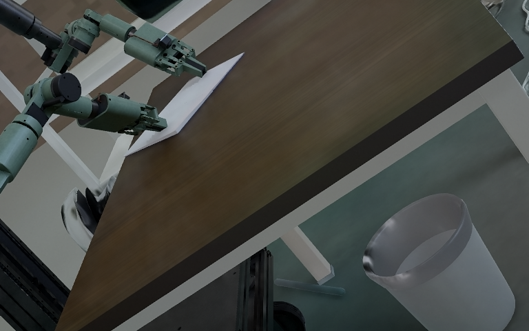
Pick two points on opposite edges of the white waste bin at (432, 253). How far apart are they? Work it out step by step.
True size ≈ 22.4 cm
Edges: (396, 298), (488, 250)
Apparent size = √((488 - 396)² + (298 - 250)²) = 104 px
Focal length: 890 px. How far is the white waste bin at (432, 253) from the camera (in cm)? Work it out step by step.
Distance from the camera = focal length · true size / apparent size = 890 · 22.4 / 104 = 191.7 cm
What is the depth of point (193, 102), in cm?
199.6
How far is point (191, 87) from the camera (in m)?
2.141
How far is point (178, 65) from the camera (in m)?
2.146
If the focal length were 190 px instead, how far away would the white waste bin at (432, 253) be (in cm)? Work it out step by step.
Distance from the camera = focal length · true size / apparent size = 190 · 22.4 / 104 = 40.9 cm
